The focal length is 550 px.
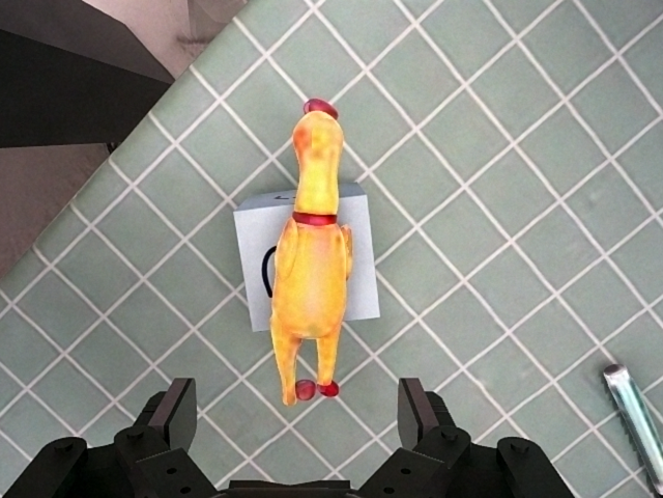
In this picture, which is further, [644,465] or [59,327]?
[644,465]

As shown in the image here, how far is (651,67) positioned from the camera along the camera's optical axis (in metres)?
0.337

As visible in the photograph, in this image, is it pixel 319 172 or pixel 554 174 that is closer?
pixel 319 172

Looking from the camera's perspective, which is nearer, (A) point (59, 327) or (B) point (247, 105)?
(B) point (247, 105)

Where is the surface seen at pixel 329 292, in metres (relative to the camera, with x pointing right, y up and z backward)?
(-0.001, -0.020, -0.254)

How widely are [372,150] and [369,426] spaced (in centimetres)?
18.8

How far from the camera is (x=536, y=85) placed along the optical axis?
33.8 centimetres

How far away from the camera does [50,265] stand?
0.354 metres

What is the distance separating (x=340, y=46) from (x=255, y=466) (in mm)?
287

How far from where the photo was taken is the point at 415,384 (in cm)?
19.6

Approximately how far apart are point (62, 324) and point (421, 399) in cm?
27.5

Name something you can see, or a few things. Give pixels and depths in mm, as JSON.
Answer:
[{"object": "yellow rubber chicken", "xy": [313, 267], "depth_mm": 250}]

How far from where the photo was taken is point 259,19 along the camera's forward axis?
32.6cm

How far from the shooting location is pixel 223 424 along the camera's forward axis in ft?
1.248

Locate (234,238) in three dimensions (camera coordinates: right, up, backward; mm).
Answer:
(-63, 7, -353)

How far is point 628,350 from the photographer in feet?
1.230

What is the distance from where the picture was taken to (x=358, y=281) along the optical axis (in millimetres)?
288

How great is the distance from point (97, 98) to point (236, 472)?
20.03 inches
